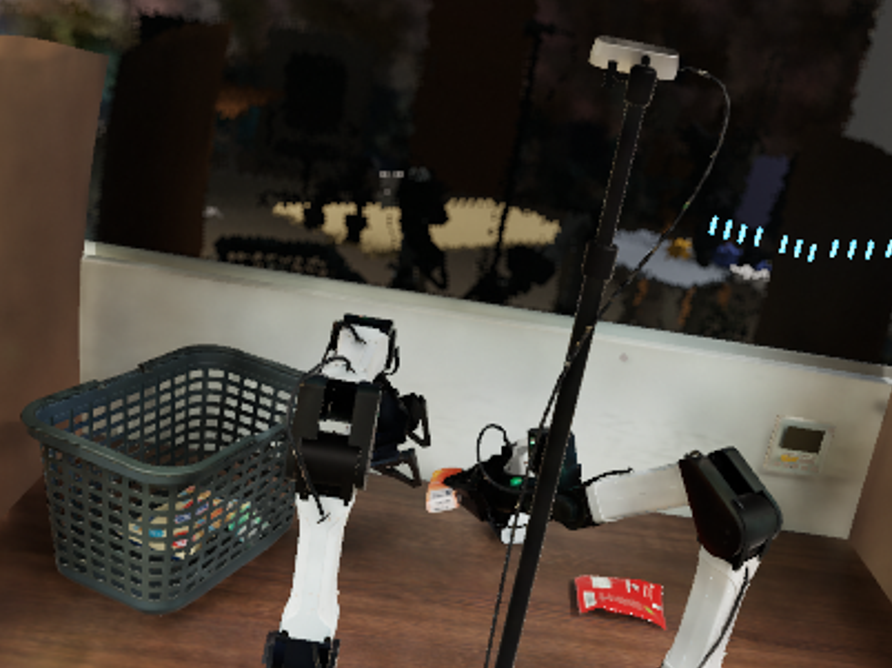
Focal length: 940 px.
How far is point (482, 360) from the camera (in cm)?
185.0
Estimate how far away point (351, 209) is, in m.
1.773
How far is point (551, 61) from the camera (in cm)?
170.2
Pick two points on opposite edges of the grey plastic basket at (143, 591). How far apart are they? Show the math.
Actual size ~ 39.5 cm
Edges: (153, 359), (209, 589)
Apparent size = sqrt((209 - 153)**2 + (589 - 359)**2) = 237 px
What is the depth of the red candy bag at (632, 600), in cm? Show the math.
Actual size ~ 15.8 cm
Edges: (577, 588), (663, 607)
Apparent size = sqrt((663 - 577)**2 + (607 - 588)**2) = 88 px
Distance = focal length * actual size / apparent size = 940 * 15.8 / 88 = 168.8 cm
